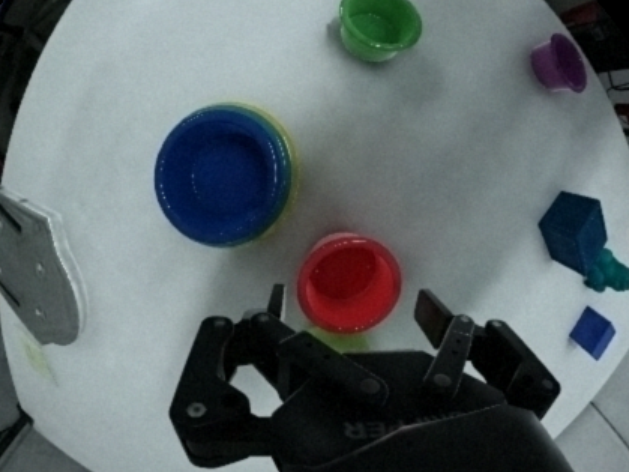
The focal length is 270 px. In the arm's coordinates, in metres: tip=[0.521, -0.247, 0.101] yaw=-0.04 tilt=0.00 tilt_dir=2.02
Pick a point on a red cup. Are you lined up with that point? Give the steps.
Red cup: pixel (379, 295)
Going straight down, the gripper lands at: (342, 271)
Gap right in the image ≈ 0.024 m
Gap up in the image ≈ -0.009 m
Image right, in the arm's axes = (cos(yaw), sin(yaw)) = (cos(-0.04), sin(-0.04)) = (0.999, -0.040)
Image up, in the arm's axes = (-sin(yaw), cos(yaw)) = (0.040, 0.999)
Move = gap right * image right + gap up * image up = 0.024 * (0.999, -0.040) + (-0.009) * (0.040, 0.999) = (0.024, -0.010) m
Goal = tip + move = (0.521, -0.247) + (0.024, -0.010) = (0.545, -0.257) m
Length of the move = sqrt(0.024^2 + (-0.010)^2) = 0.026 m
Lined up (within 0.02 m)? 0.026 >= 0.02, so no
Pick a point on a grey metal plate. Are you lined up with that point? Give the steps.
Grey metal plate: pixel (35, 263)
Going straight down, the gripper lands at: (342, 271)
Gap right in the image ≈ -0.317 m
Gap up in the image ≈ -0.006 m (measured parallel to the ground, though from here the point appears above the landing spot)
Image right, in the arm's axes = (cos(yaw), sin(yaw)) = (cos(-0.04), sin(-0.04)) = (0.999, -0.040)
Image up, in the arm's axes = (-sin(yaw), cos(yaw)) = (0.040, 0.999)
Move = gap right * image right + gap up * image up = -0.317 * (0.999, -0.040) + (-0.006) * (0.040, 0.999) = (-0.317, 0.007) m
Goal = tip + move = (0.521, -0.247) + (-0.317, 0.007) = (0.204, -0.240) m
Length of the move = sqrt((-0.317)^2 + 0.007^2) = 0.317 m
Lined up (within 0.02 m)? 0.317 >= 0.02, so no
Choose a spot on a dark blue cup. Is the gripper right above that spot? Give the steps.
Dark blue cup: pixel (237, 169)
Going straight down, the gripper lands at: (342, 271)
Gap right in the image ≈ -0.078 m
Gap up in the image ≈ 0.074 m
Image right, in the arm's axes = (cos(yaw), sin(yaw)) = (cos(-0.04), sin(-0.04)) = (0.999, -0.040)
Image up, in the arm's axes = (-sin(yaw), cos(yaw)) = (0.040, 0.999)
Move = gap right * image right + gap up * image up = -0.078 * (0.999, -0.040) + 0.074 * (0.040, 0.999) = (-0.075, 0.077) m
Goal = tip + move = (0.521, -0.247) + (-0.075, 0.077) = (0.446, -0.170) m
Length of the move = sqrt((-0.075)^2 + 0.077^2) = 0.107 m
Lined up (within 0.02 m)? 0.107 >= 0.02, so no
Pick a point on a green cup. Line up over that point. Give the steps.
Green cup: pixel (365, 27)
Going straight down, the gripper lands at: (342, 271)
Gap right in the image ≈ 0.006 m
Gap up in the image ≈ 0.189 m
Image right, in the arm's axes = (cos(yaw), sin(yaw)) = (cos(-0.04), sin(-0.04)) = (0.999, -0.040)
Image up, in the arm's axes = (-sin(yaw), cos(yaw)) = (0.040, 0.999)
Move = gap right * image right + gap up * image up = 0.006 * (0.999, -0.040) + 0.189 * (0.040, 0.999) = (0.014, 0.189) m
Goal = tip + move = (0.521, -0.247) + (0.014, 0.189) = (0.535, -0.058) m
Length of the move = sqrt(0.014^2 + 0.189^2) = 0.190 m
Lined up already (within 0.02 m)? 0.190 >= 0.02, so no
